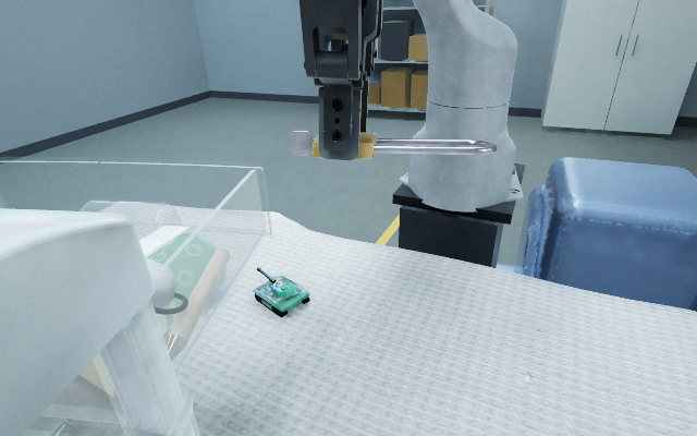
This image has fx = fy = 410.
Report the point-to-point distance between point column 489, row 256 and the yellow padlock located at column 412, row 147. Reply in plain English.

The distance is about 40 cm.

In this picture, how far from the camera is the yellow padlock located at column 412, row 147? Reply in plain English.

It's roughly 23 cm from the lens.

Estimate the distance between the camera and point column 615, row 262. Reply in plain English.

56 cm, roughly.

From the camera's point of view, is point column 460, row 305 more than 20 cm away?

yes

